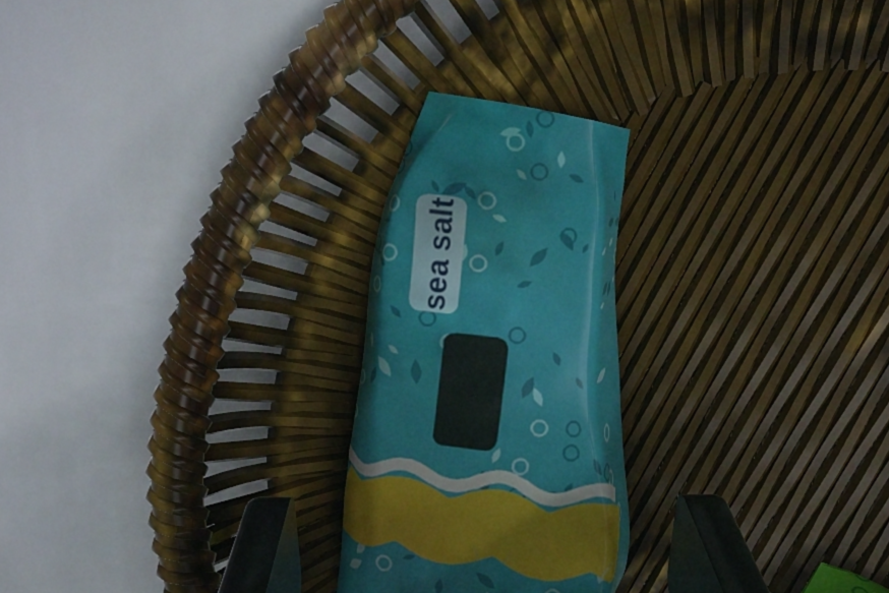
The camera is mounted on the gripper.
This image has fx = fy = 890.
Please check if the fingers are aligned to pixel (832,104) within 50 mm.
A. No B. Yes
A.

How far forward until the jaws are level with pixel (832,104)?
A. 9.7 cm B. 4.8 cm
B.

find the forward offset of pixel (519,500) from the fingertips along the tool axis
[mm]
9 mm

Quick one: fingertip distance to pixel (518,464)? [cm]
1.4 cm

